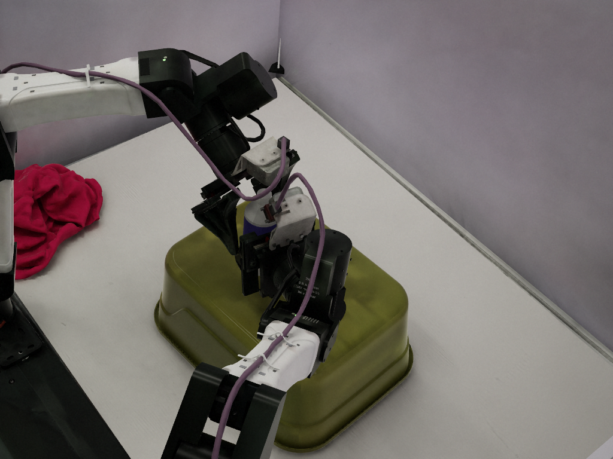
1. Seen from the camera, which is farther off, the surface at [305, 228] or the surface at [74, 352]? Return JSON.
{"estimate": "surface at [74, 352]"}
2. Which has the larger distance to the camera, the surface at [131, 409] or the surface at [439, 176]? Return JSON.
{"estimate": "surface at [439, 176]"}
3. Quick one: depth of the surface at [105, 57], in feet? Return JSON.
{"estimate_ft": 5.5}
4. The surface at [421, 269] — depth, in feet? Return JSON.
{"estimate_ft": 5.2}
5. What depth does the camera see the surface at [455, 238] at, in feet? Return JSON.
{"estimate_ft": 5.4}
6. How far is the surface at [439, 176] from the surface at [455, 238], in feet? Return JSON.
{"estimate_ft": 0.4}
